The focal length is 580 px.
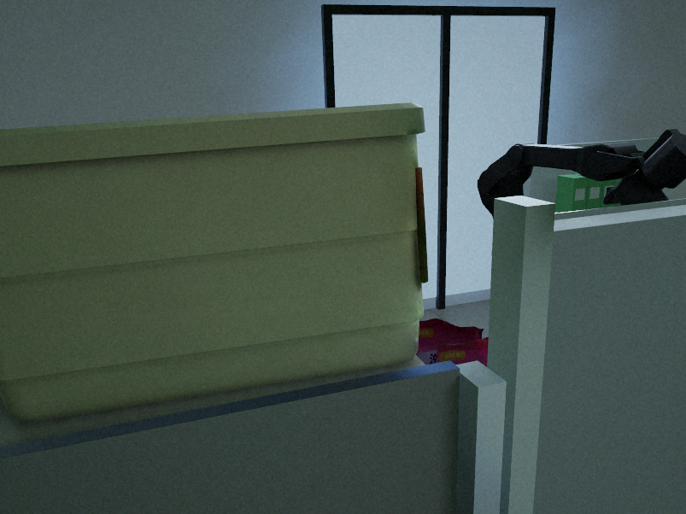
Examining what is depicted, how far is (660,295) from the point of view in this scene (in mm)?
601

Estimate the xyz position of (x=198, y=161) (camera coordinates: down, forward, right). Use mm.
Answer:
(-84, 514, -127)

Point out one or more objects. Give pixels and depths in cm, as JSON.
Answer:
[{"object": "beige storage tub", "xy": [151, 289], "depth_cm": 52.7}]

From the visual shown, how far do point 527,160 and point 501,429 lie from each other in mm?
626

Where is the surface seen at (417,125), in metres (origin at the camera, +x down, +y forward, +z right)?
(-0.127, 0.568, 0.072)

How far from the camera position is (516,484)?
58.4cm

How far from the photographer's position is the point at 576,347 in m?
0.58

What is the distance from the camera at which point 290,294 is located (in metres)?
0.57

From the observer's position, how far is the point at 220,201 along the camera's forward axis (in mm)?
527

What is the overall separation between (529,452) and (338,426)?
19.9 cm

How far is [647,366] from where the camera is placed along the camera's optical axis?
2.034 ft

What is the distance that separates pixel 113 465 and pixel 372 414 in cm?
23.1

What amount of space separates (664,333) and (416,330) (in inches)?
10.24

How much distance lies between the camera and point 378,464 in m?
0.56

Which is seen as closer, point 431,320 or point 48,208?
point 48,208

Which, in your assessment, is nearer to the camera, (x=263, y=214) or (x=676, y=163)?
(x=263, y=214)

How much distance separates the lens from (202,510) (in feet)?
1.67

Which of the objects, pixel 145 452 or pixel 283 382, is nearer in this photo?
pixel 145 452
